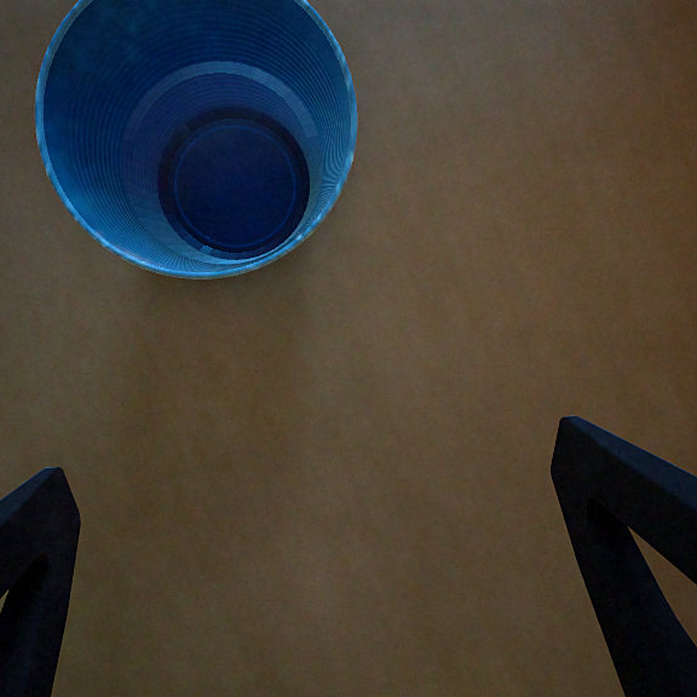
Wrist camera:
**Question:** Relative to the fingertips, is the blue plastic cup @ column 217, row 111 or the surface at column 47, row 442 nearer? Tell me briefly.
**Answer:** It would be the blue plastic cup @ column 217, row 111.

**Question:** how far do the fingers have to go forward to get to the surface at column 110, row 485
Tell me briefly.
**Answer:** Close to 9.0 cm.

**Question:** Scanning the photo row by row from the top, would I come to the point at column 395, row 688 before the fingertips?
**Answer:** No.

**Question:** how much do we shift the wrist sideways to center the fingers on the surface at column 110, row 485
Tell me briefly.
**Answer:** Should be 7.4 cm to the left.

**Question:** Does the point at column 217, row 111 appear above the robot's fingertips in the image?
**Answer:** Yes.

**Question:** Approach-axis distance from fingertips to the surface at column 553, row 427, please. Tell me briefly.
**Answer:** Approximately 9.4 cm.

